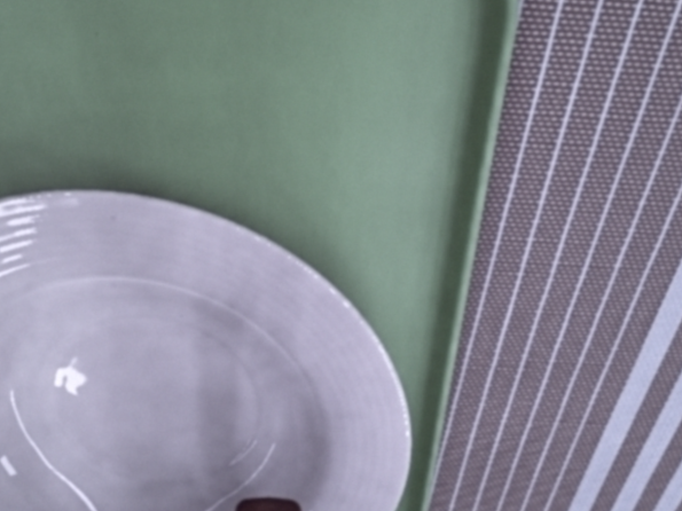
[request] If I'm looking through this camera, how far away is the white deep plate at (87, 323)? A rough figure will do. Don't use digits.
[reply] seven inches
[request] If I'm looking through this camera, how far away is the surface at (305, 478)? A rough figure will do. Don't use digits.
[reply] eight inches
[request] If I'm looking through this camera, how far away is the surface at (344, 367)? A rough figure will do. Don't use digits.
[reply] six inches
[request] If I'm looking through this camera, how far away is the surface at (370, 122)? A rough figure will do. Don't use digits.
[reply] six inches
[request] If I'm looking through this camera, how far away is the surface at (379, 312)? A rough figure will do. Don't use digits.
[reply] eight inches
